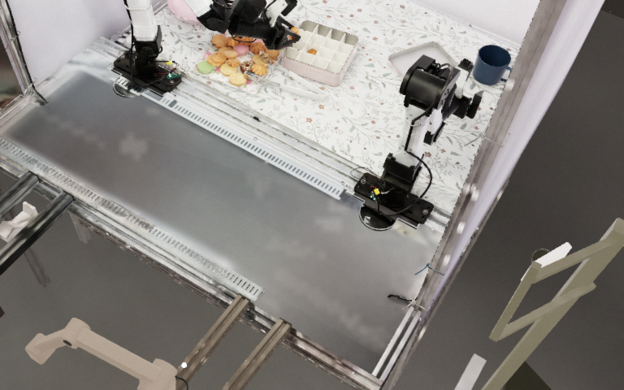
Let me know the depth of the dark blue mug seen at [485, 68]. In centimeters, please.
193
Depth reading at the point at [80, 236], in centimeters?
241
What's the depth to the floral tray seen at [215, 75], in centimeters?
191
Which would the camera see as farther away: the point at [415, 24] or the point at [435, 198]?
point at [415, 24]
Please tell me the depth of the compartment box seen at [339, 44] as seen from the camera. In centimeters, please.
196
What depth would a depth sensor at the camera report for the point at [257, 164], in centimeters?
173
depth of the point at [451, 127]
In centimeters, please.
186
